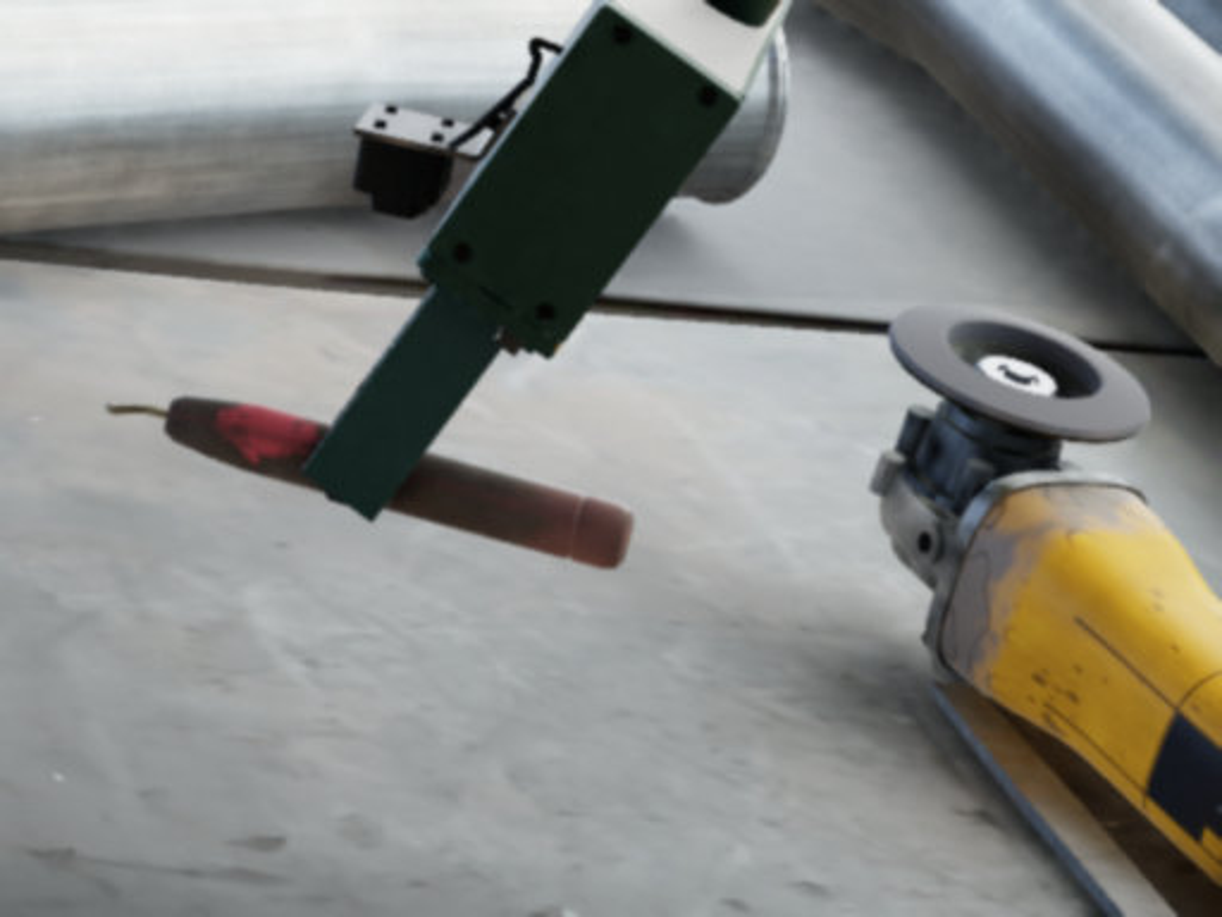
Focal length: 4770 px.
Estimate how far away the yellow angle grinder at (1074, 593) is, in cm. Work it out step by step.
Actual size ≈ 9.4 cm
Edge pixels: (926, 646), (1186, 554)
Size in pixels = √((1186 − 926)² + (646 − 554)²) = 276 px
Distance = focal length × actual size / size in pixels = 4770 × 9.4 / 276 = 162.5 cm
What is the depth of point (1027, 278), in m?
2.09
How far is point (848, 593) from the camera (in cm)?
169.1
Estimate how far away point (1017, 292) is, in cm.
206.8
